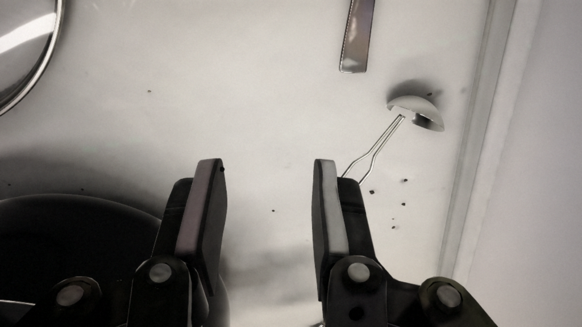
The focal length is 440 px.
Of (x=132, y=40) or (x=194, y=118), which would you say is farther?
(x=194, y=118)

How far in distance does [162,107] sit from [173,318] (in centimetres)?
20.9

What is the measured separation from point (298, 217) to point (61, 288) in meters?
0.253

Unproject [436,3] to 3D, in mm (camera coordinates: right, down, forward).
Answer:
(79, -87, 236)

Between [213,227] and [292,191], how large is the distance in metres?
0.204

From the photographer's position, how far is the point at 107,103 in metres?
0.276

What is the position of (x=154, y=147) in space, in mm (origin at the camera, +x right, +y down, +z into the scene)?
(-93, -11, 298)

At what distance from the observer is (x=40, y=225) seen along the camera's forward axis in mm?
271

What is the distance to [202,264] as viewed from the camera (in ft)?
0.353

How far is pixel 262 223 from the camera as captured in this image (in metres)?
0.345

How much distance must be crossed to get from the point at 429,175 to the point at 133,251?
0.685 ft

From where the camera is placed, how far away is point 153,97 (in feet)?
0.897

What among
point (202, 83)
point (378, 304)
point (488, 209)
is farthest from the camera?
point (488, 209)

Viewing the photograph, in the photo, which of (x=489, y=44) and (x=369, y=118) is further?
(x=369, y=118)

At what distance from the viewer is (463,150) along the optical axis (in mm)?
291

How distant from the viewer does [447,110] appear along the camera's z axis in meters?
0.279

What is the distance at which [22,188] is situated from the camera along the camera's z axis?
32.1cm
